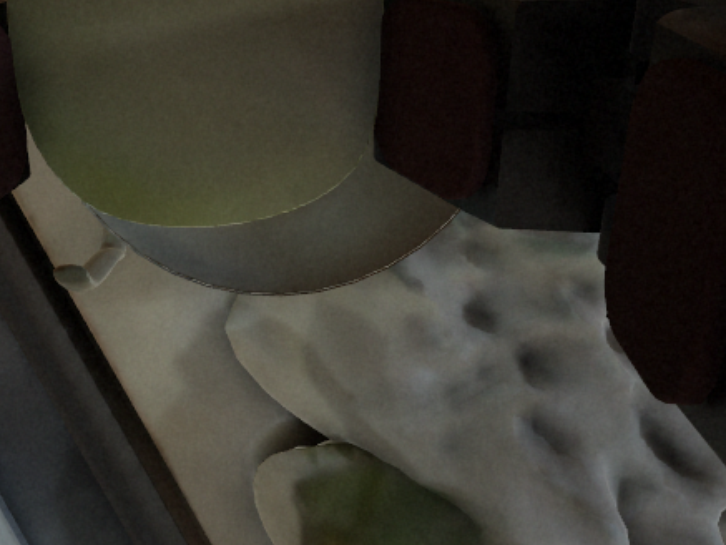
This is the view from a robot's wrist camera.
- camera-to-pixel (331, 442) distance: 38.6 cm.
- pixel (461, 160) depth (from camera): 12.1 cm.
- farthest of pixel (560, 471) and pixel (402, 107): Pixel (560, 471).
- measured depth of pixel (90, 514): 40.7 cm.
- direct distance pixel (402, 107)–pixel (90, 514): 35.4 cm.
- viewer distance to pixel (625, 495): 37.2 cm.
